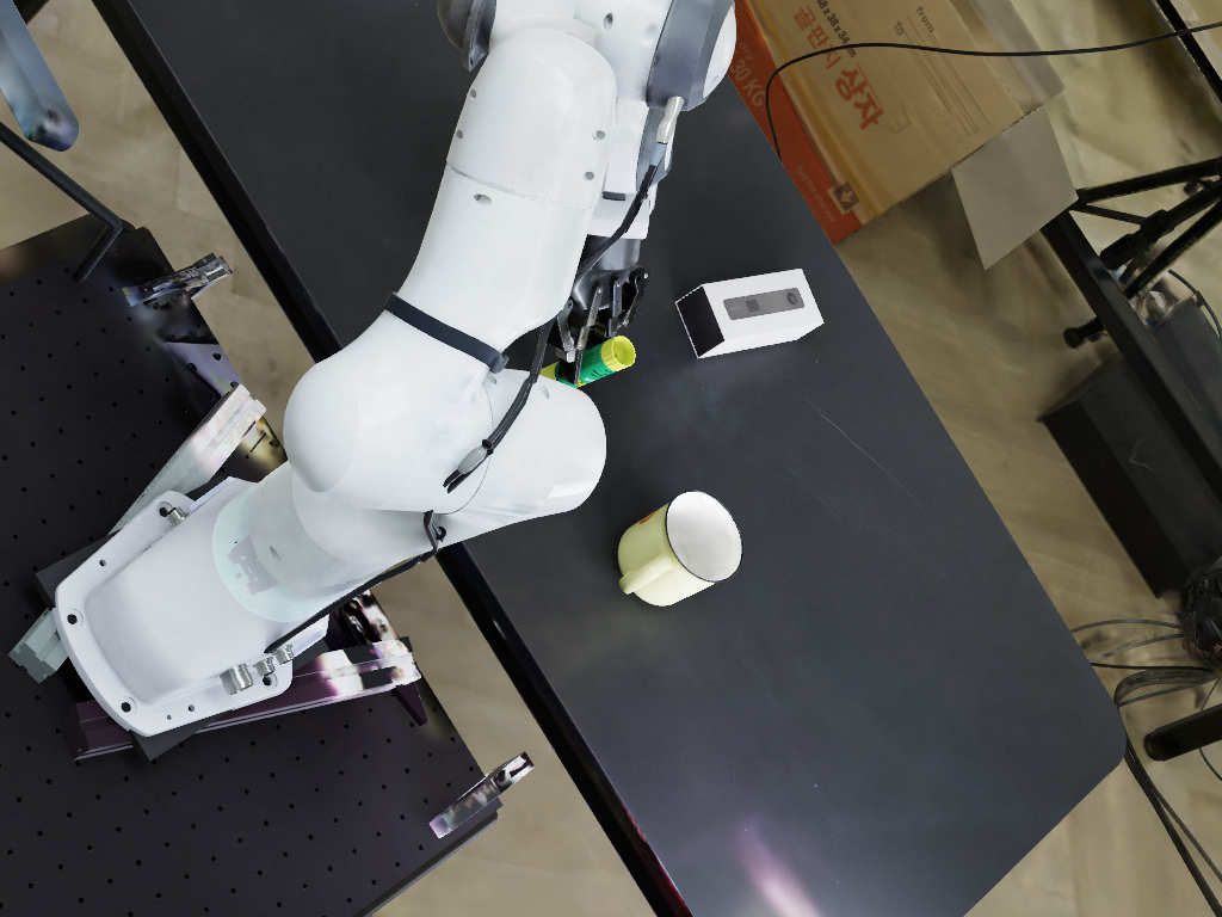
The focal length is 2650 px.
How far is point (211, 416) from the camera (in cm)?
221.7
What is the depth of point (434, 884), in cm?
319.7
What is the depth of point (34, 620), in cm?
207.2
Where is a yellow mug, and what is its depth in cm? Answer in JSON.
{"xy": [664, 553], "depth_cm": 250.2}
